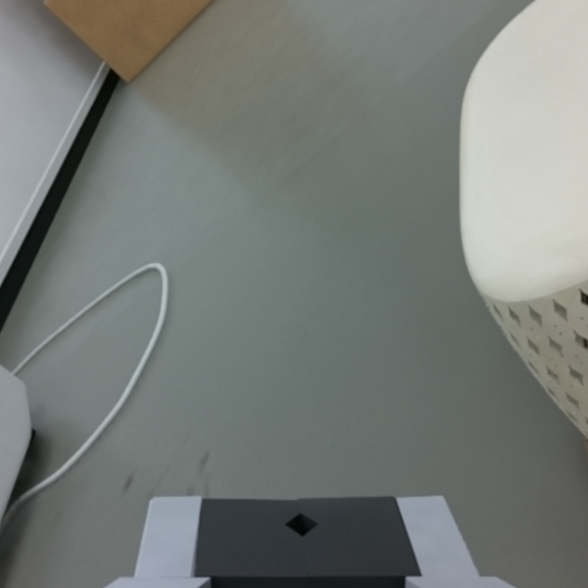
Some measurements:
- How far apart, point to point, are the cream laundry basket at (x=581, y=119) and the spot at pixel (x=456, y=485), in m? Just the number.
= 0.242
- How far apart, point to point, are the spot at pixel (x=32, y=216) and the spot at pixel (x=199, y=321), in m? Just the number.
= 1.049
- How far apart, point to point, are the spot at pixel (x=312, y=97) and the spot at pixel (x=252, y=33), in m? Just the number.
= 0.593
